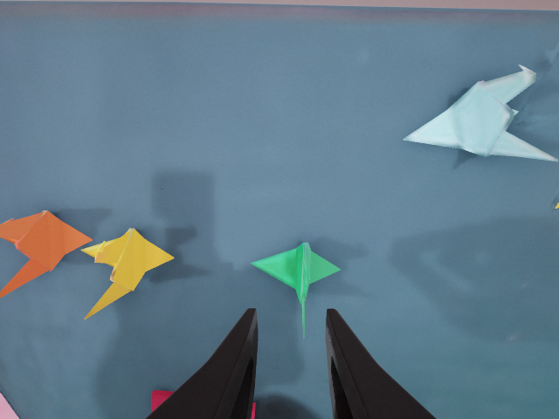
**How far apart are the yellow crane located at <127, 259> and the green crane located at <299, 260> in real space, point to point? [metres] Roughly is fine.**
about 0.10 metres

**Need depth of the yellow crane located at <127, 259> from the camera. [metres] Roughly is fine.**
about 0.17 metres

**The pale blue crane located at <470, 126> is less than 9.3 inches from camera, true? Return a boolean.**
true

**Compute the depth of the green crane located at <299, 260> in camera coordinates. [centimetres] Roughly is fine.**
about 17 centimetres

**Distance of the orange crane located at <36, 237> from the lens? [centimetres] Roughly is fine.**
about 17 centimetres

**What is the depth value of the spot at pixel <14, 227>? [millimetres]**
about 153 millimetres

